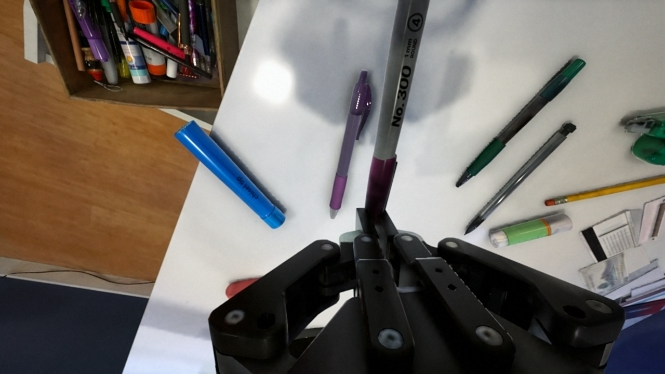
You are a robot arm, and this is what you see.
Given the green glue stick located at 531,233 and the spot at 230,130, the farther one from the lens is the green glue stick located at 531,233.
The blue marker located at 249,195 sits 9.3 inches from the camera.
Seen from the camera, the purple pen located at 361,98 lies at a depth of 8.1 inches.
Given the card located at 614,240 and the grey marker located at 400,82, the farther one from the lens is the card.
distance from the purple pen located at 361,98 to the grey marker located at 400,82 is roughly 3.7 inches
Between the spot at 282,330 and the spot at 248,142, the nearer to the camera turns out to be the spot at 282,330.
